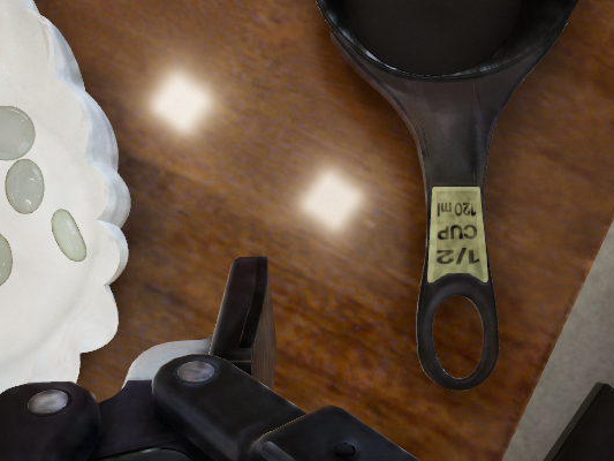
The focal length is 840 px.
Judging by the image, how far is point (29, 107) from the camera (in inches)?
11.01

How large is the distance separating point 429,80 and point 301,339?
92mm

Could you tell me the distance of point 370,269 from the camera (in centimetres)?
27.2

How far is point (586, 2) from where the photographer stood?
0.28 m

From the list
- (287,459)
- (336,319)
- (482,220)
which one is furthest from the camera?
(336,319)

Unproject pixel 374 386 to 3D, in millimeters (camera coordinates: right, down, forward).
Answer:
(22, 50, 268)

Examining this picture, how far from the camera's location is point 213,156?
0.28 meters

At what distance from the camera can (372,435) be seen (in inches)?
3.57

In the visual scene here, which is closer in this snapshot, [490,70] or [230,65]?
[490,70]

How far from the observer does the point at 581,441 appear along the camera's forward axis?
2.951 feet

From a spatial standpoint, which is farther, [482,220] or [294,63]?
[294,63]

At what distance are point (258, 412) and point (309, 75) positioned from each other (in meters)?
0.19

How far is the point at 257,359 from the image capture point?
0.13 metres

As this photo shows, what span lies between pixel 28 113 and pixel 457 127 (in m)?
0.14

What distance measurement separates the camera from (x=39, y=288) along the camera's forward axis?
0.28 m

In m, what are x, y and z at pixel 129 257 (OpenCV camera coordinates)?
(-0.058, 0.009, 0.275)

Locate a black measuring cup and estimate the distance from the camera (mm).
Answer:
(464,88), 237 mm
